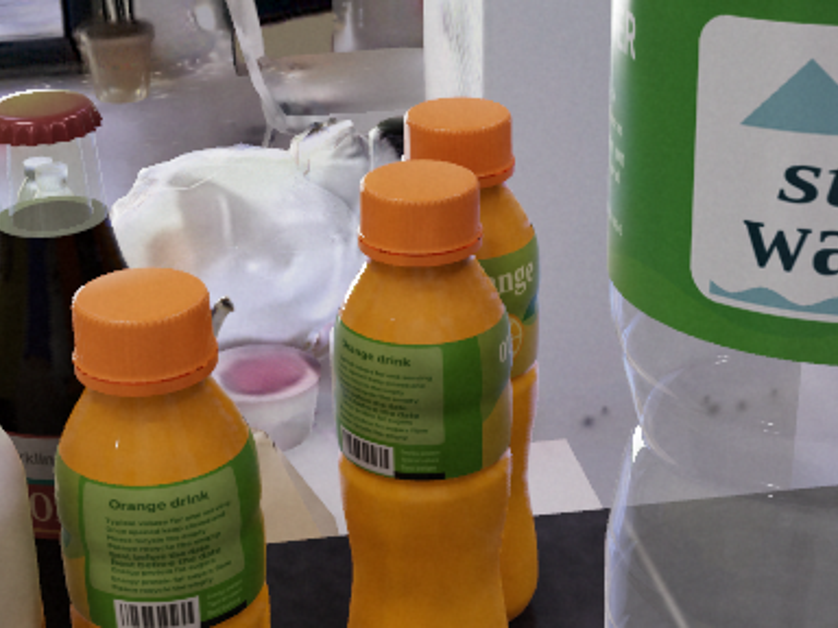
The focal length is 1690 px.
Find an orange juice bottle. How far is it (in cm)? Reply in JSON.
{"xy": [444, 382], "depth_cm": 42.6}
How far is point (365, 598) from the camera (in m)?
0.468
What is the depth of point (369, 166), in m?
1.595
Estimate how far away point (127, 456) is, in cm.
36.6
